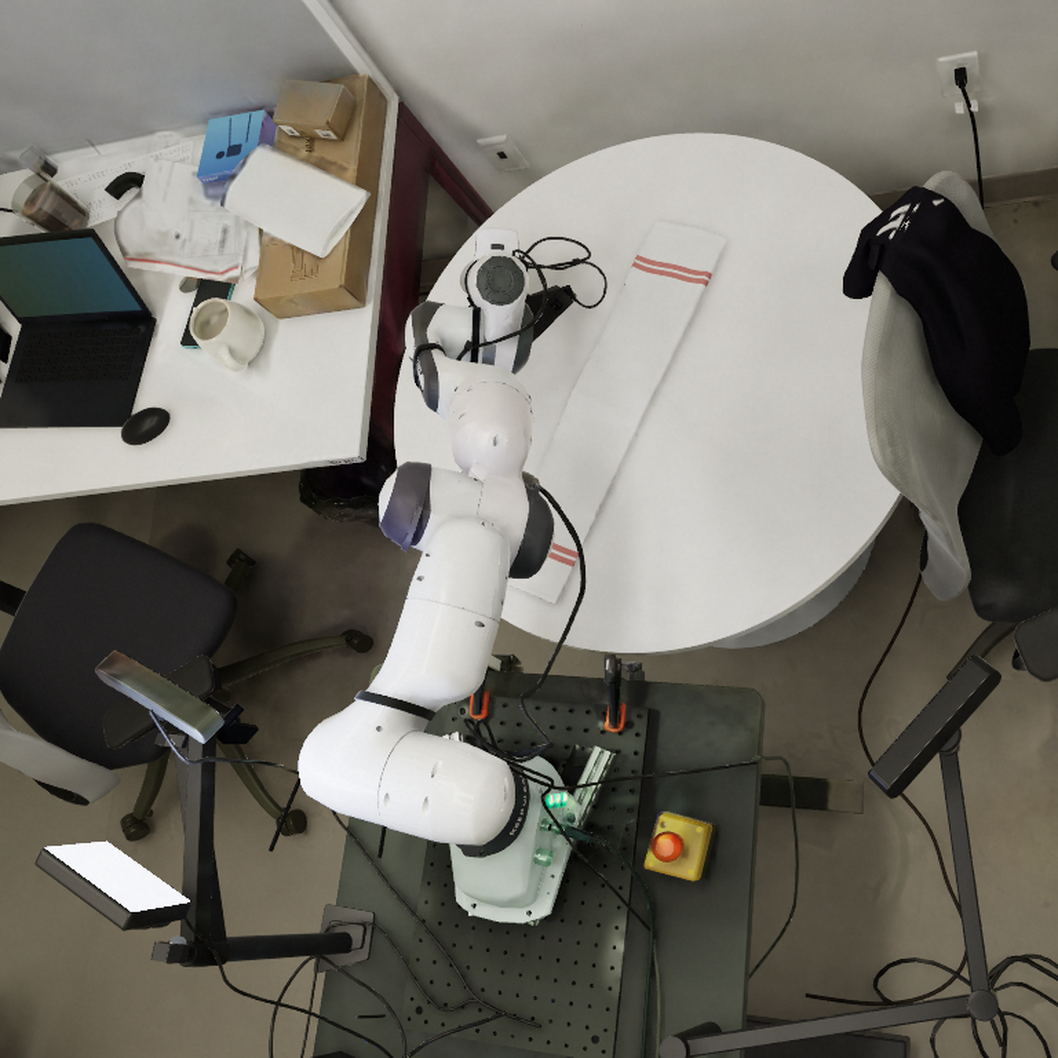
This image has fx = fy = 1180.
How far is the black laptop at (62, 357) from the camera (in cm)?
218.5
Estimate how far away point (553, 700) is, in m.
1.69
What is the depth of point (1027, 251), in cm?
256.7
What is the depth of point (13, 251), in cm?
219.9
